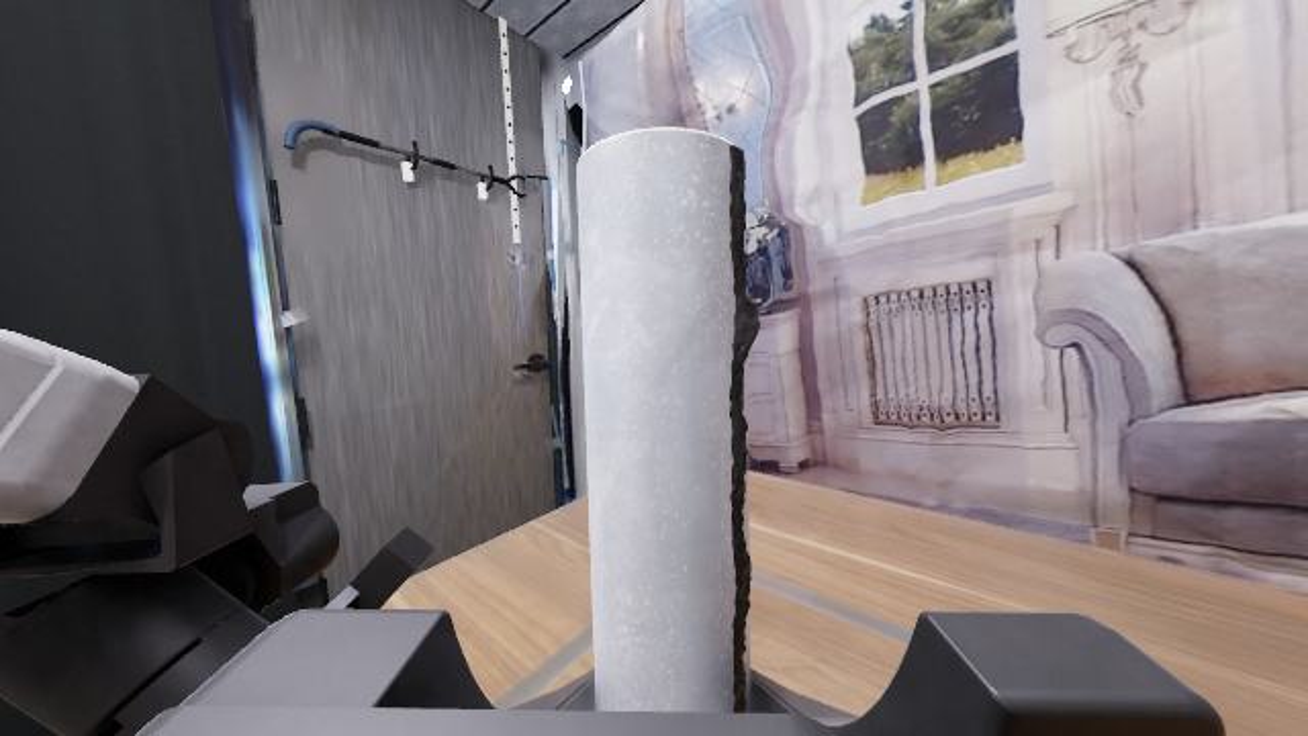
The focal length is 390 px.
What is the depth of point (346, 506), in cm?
132.5
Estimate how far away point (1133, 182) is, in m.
0.400
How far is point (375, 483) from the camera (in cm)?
138.6
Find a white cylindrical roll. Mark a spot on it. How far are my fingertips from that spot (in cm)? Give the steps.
Where the fingertips would meet: pixel (668, 677), depth ≈ 13.1 cm
White cylindrical roll: pixel (648, 497), depth ≈ 9.1 cm
Ahead = object depth - fingertip depth = 9.1 - 13.1 = -4.0 cm
Right of the fingertips ≈ -0.6 cm
Down from the fingertips ≈ -7.4 cm
Total distance = √(ahead² + right² + down²) = √((-4.0)² + (-0.6)² + (-7.4)²) = 8.4 cm
